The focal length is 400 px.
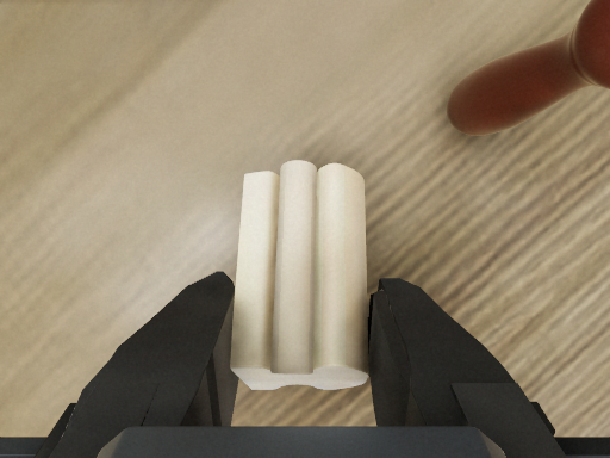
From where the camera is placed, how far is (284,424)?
0.451 ft

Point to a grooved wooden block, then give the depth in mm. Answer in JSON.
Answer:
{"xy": [332, 203], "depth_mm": 90}

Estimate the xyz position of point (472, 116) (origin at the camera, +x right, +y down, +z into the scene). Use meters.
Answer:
(0.046, -0.031, 0.110)

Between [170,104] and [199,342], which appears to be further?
[170,104]

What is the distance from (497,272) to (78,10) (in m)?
0.16

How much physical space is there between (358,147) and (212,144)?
0.154 ft

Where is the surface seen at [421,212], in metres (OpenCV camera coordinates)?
(0.038, -0.005, 0.131)

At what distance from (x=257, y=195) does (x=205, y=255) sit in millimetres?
47

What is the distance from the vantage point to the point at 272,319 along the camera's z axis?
0.284ft

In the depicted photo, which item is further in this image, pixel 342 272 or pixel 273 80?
pixel 273 80

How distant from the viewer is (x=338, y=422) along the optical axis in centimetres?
13.8

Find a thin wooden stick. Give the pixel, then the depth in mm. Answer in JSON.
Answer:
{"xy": [292, 319], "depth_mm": 81}

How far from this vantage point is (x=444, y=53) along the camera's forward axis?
12.6 centimetres

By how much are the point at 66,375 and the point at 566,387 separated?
172 mm

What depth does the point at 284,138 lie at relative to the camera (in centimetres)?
12.8

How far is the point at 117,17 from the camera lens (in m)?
0.12

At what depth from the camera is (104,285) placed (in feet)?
0.43

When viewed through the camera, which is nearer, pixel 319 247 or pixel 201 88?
pixel 319 247

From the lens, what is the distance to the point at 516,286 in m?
0.13
